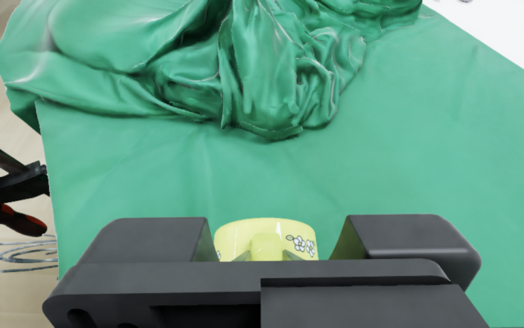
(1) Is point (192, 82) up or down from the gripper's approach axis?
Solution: Up.
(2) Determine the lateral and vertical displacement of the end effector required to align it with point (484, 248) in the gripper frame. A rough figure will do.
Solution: Right 23 cm, down 9 cm.
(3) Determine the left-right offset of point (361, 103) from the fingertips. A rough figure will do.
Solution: Right 14 cm.
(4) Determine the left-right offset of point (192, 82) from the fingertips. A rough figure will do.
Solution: Left 8 cm.
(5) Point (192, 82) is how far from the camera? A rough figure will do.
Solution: Approx. 30 cm.
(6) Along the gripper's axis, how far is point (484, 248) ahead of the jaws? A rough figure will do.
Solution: Approx. 8 cm.
